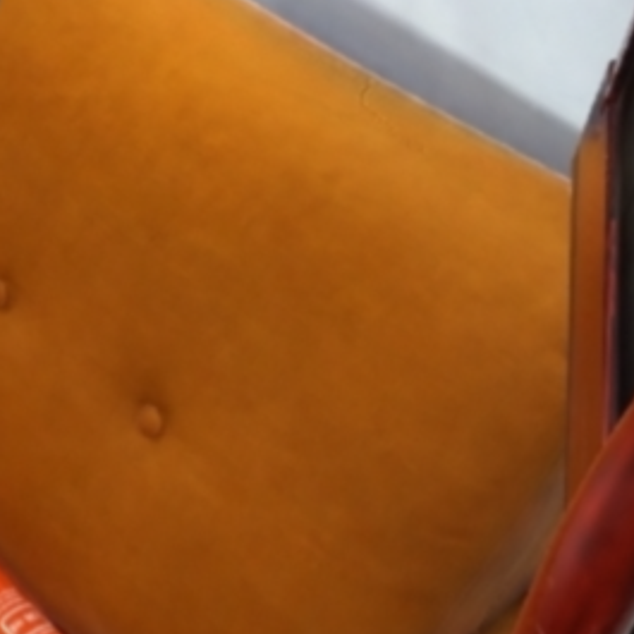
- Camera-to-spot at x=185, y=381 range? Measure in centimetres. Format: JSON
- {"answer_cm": 101.5}
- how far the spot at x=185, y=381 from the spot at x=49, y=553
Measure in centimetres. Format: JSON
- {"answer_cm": 18.7}
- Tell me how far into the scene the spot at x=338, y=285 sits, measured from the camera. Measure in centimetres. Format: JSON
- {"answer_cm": 97.2}
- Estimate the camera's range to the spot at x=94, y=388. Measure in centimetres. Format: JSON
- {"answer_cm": 105.5}
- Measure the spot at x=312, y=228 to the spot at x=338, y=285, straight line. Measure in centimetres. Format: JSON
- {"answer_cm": 4.5}
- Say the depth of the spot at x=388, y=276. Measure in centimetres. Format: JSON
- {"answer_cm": 96.2}
